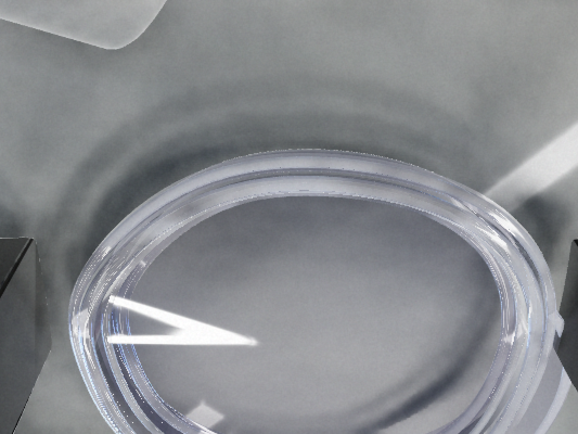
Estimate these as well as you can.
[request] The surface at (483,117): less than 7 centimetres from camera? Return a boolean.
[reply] false
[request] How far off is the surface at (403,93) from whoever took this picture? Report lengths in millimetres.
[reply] 113 millimetres
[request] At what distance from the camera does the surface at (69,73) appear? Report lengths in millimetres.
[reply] 109 millimetres
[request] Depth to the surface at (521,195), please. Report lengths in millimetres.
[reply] 124 millimetres
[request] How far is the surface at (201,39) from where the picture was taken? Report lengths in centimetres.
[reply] 10.7 centimetres
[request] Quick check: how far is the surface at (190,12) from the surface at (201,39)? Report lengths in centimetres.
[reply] 0.4 centimetres
